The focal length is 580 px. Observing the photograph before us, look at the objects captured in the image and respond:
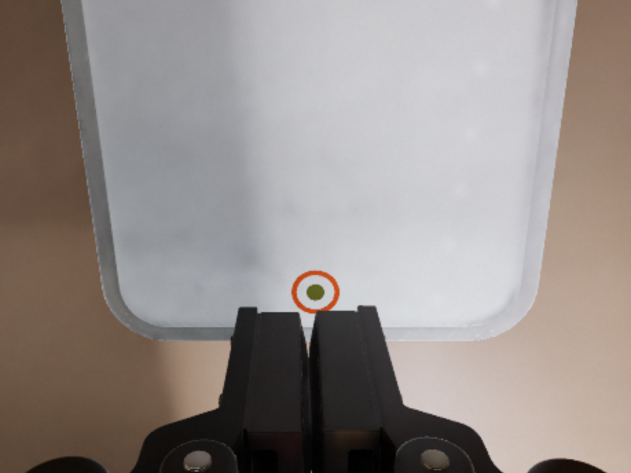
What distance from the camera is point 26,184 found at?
0.304 meters

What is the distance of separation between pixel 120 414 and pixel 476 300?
0.823 feet

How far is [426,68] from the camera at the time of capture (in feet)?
0.561

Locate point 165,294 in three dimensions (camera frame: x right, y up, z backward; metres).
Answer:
(-0.051, -0.020, -0.196)

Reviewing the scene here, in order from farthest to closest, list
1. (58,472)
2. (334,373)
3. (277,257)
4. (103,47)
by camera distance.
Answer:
(277,257), (103,47), (334,373), (58,472)

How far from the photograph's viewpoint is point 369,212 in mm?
186

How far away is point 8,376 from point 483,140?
1.017ft

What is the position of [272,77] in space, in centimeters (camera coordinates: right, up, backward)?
(-1.3, 4.7, -17.2)

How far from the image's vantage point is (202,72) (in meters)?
0.171

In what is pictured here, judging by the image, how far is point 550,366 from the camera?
345 millimetres

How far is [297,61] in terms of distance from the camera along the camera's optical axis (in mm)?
170

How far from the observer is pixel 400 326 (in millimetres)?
201

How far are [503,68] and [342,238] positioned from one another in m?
0.070

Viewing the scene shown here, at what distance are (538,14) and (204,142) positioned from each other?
0.104 metres

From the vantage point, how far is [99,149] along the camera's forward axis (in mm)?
179

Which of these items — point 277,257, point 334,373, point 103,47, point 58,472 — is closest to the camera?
point 58,472

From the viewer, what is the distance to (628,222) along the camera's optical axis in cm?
31.4

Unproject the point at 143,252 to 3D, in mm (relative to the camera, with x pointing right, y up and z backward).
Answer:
(-57, -5, -191)

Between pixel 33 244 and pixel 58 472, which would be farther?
pixel 33 244

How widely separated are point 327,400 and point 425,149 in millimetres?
96

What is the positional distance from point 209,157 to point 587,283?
9.43 inches

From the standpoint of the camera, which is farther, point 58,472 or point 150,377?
point 150,377

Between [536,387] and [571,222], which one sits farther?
[536,387]
